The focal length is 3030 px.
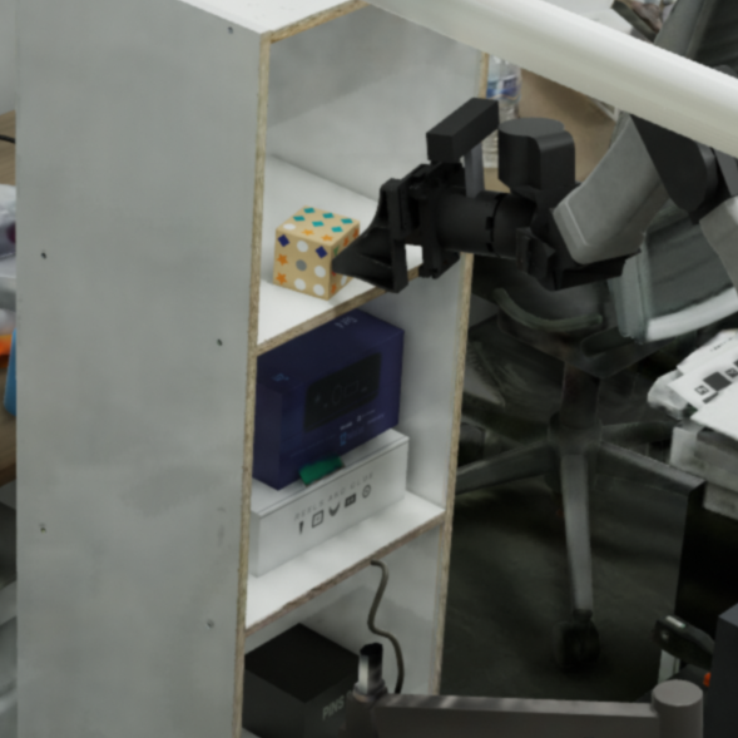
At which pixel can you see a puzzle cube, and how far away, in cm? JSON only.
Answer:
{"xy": [297, 246], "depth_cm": 271.0}

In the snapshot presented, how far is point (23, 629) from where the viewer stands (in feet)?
9.890

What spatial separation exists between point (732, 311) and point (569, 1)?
58.0 centimetres

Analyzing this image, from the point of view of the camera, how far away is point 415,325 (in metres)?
2.923

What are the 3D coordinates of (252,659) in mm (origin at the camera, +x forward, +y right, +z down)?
(3135, -120, 300)

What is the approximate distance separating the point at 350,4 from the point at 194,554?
547 millimetres

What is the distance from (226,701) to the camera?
2833mm

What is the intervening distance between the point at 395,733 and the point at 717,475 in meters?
1.691

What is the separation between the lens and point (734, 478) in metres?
3.547

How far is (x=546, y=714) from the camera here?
1.913m

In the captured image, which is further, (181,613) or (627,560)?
(627,560)

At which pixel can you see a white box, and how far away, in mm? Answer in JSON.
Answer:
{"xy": [342, 498], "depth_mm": 2921}

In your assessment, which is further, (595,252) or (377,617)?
(377,617)

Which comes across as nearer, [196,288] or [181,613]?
[196,288]

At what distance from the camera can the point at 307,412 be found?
2.859 m

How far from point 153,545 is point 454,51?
1.758ft

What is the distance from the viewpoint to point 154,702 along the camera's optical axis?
9.544 ft

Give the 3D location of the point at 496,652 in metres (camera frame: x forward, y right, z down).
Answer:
(4.164, 0.175, 0.388)

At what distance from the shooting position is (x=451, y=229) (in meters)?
2.637
